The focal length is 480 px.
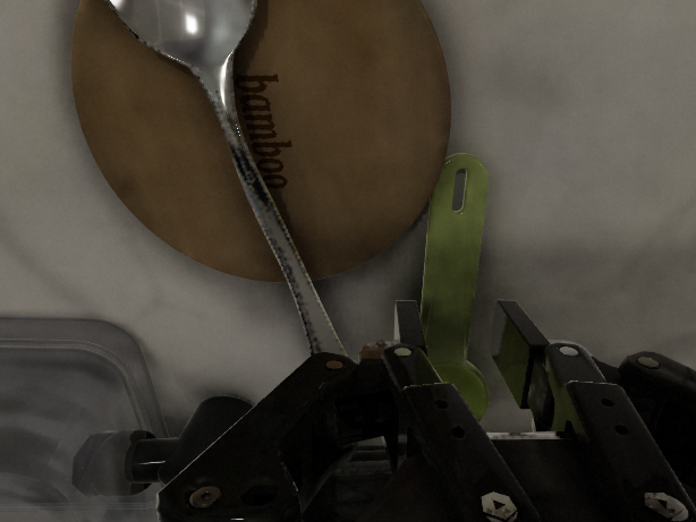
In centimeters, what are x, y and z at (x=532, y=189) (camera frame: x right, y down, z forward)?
(6.0, -2.2, 15.7)

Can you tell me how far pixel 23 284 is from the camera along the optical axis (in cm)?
17.6

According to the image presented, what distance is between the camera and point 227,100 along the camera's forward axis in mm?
122

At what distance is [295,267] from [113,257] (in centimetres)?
6.5

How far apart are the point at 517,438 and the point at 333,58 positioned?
101 millimetres

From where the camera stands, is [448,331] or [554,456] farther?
[448,331]

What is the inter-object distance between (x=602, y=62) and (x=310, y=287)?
10.8cm

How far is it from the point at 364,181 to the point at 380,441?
5.48 inches

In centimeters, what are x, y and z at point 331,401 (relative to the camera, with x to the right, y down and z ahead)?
(-0.4, 3.5, 11.4)

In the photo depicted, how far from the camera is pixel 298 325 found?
0.187m

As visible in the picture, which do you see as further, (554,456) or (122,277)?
(122,277)

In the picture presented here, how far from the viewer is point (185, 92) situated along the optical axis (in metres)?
0.132

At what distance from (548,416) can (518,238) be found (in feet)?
0.216

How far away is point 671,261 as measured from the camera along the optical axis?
0.564 ft

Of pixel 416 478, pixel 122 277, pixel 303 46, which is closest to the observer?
pixel 416 478

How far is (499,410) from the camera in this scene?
216mm

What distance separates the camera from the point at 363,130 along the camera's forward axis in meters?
0.137

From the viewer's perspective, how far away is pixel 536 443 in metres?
0.091

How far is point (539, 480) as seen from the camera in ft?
0.264

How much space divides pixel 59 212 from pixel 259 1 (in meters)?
0.093

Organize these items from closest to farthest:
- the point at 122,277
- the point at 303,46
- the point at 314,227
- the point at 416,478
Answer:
1. the point at 416,478
2. the point at 303,46
3. the point at 314,227
4. the point at 122,277

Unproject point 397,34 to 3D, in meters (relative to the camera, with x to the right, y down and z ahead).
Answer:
(0.013, -0.055, 0.125)

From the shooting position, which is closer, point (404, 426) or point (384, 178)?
point (404, 426)
